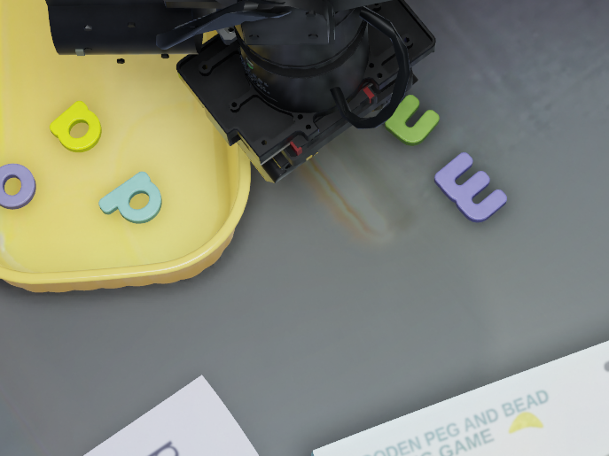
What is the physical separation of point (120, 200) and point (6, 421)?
0.129m

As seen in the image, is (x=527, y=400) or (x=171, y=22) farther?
(x=527, y=400)

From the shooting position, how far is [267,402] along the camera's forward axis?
3.226 feet

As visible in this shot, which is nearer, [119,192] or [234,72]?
[234,72]

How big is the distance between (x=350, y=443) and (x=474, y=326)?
0.325 feet

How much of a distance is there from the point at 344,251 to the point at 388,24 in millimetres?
250

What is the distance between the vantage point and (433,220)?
1008mm

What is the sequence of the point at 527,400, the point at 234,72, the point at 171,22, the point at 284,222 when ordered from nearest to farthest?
the point at 171,22 < the point at 234,72 < the point at 527,400 < the point at 284,222

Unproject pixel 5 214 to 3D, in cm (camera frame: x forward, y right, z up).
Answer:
(100.9, -15.9, 0.7)

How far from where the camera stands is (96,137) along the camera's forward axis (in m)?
1.013

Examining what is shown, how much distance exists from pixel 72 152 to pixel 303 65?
261 mm

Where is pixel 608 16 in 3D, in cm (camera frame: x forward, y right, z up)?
(103.8, 16.7, 11.6)

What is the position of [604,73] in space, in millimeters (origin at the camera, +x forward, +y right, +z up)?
(1029, 163, 84)

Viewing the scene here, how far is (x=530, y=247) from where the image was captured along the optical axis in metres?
1.004

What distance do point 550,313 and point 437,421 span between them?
0.310 feet

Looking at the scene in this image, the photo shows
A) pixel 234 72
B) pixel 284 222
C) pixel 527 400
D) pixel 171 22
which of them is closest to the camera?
pixel 171 22

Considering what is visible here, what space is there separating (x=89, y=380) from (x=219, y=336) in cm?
7.1

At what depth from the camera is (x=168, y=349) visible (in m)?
0.991

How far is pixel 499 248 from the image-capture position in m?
1.004

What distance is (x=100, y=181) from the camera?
101.3cm

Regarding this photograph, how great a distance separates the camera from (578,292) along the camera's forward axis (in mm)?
997

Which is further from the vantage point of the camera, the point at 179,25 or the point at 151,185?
the point at 151,185

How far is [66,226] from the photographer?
1.007 metres
